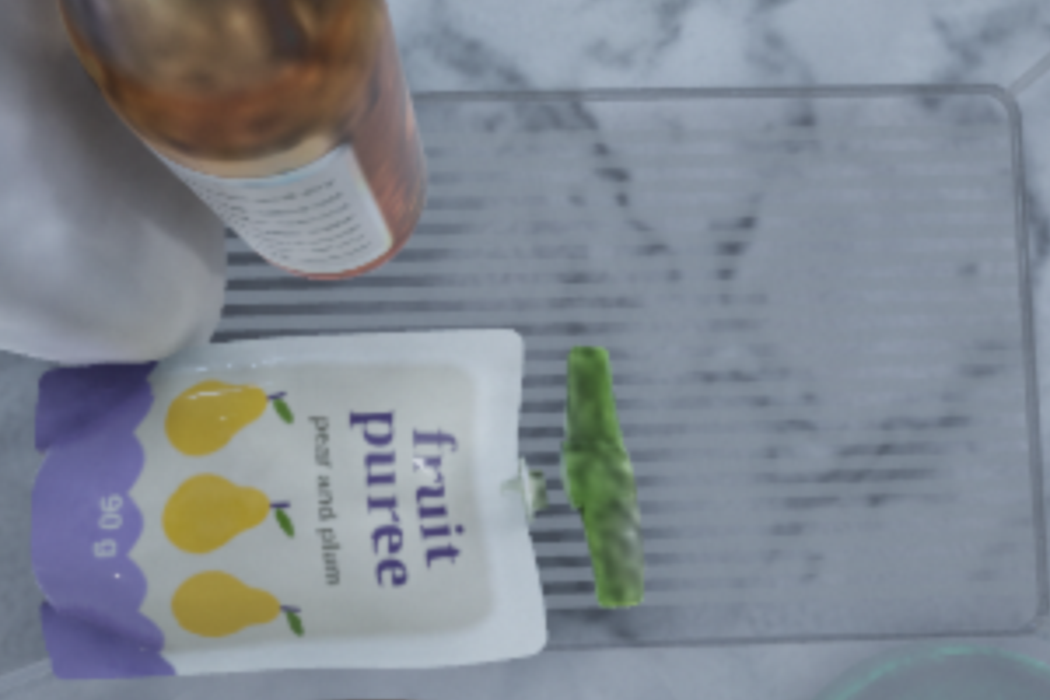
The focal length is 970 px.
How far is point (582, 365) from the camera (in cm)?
22.9
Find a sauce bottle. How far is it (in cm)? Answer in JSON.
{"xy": [288, 5], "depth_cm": 13.1}
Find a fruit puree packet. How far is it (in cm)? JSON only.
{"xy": [208, 467], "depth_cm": 20.8}
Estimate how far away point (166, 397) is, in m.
0.21
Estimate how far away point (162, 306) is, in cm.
19.7
